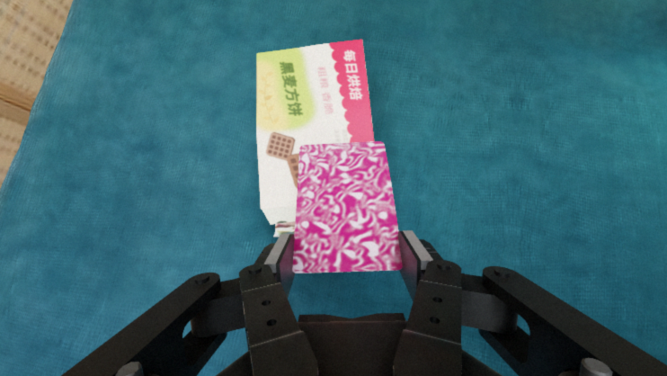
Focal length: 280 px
the playing card located at x=359, y=217 ↔ the spot at pixel x=363, y=216 distance:
0.003 metres
distance from camera to the spot at pixel x=306, y=96:
0.246 metres
depth of the playing card located at x=359, y=217:
0.157 metres
viewer distance to the spot at pixel x=526, y=315:
0.082 metres
closer to viewer the spot at pixel x=298, y=343 vs the spot at pixel x=328, y=243:
The spot at pixel x=298, y=343
dist the spot at pixel x=298, y=343 to the spot at pixel x=348, y=117:
0.204 metres
the spot at pixel x=298, y=234 distance to camera:
0.153 metres
